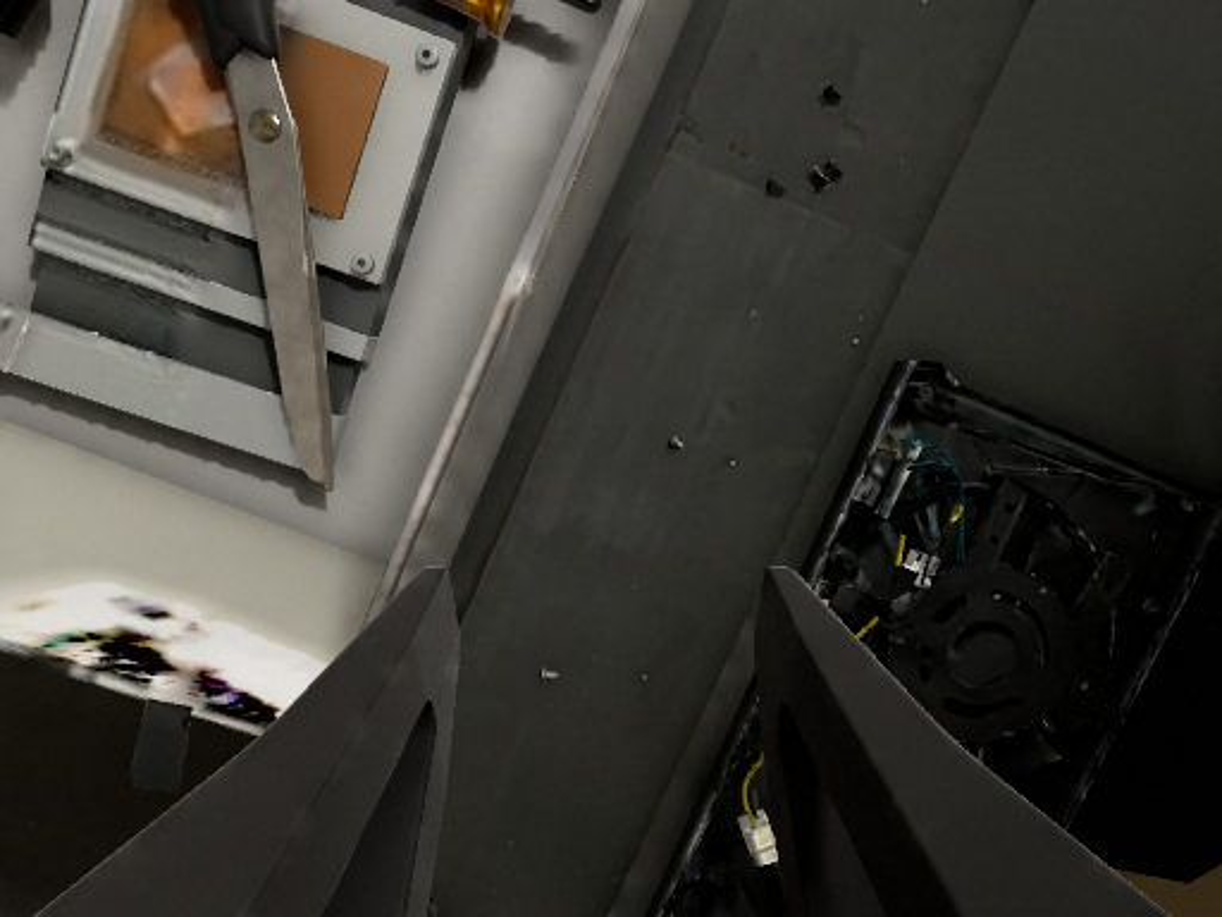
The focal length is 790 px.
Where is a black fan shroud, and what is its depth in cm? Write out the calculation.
Position in the image: (1046, 648)
Edges: (830, 505), (1152, 666)
Apparent span = sqrt((1152 - 830)^2 + (666 - 505)^2) = 360 px
True span: about 10.8 cm
Distance from the camera = focal length * true span / apparent span = 790 * 10.8 / 360 = 23.7 cm
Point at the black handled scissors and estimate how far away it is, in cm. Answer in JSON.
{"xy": [251, 37], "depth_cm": 18.2}
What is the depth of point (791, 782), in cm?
8.2
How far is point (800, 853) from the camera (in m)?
0.08
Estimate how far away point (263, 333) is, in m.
0.21
